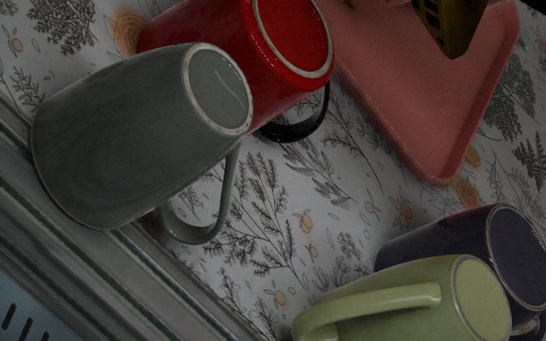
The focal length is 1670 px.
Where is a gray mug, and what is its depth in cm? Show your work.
Pixel: (159, 136)
Edges: (34, 115), (240, 151)
Size in the image = √((240 − 34)² + (151 − 115)²) = 209 px
True size ≈ 11.4 cm
Depth = focal length × true size ÷ size in the image = 1670 × 11.4 ÷ 209 = 91.1 cm
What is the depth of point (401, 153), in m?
1.16
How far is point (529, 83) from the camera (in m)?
1.36
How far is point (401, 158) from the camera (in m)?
1.16
